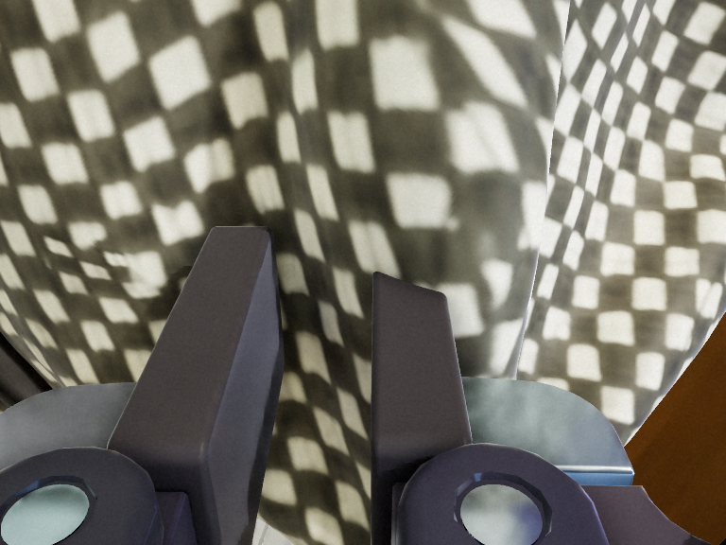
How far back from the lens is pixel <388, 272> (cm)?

6.5 centimetres

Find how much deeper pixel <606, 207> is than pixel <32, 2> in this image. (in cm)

4.4 centimetres

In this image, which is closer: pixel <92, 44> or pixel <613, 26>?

pixel <92, 44>

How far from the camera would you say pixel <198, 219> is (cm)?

8.3 centimetres

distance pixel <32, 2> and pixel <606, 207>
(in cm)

9.7 centimetres

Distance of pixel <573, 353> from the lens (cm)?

11.4 centimetres

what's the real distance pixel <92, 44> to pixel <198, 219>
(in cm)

2.3 centimetres

